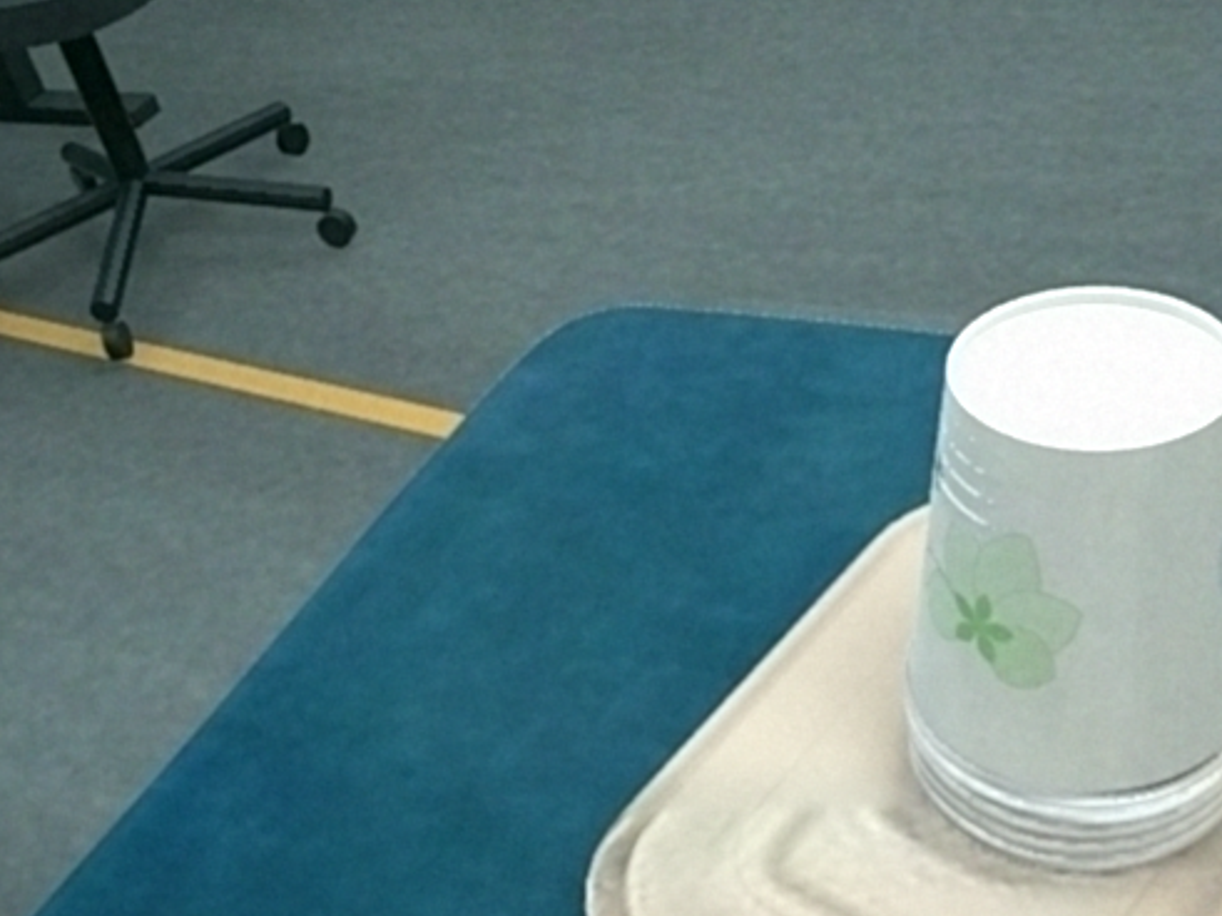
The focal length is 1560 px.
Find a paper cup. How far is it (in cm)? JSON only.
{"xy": [1016, 626], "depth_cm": 28.3}
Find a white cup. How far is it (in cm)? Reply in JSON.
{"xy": [1039, 859], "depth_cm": 31.3}
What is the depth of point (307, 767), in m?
0.447
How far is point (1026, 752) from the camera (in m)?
0.298
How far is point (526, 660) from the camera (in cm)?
46.3
